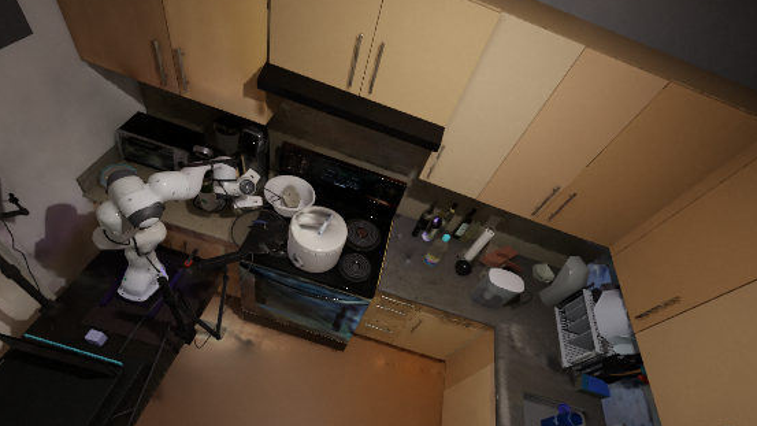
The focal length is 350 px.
The real-world width of the cabinet door at (514, 49) is close to 0.30m.
Between the laptop and the drawer at (393, 314), the one lying at greater depth is the drawer.
The longest measurement of the cabinet door at (514, 49) is around 0.75m.
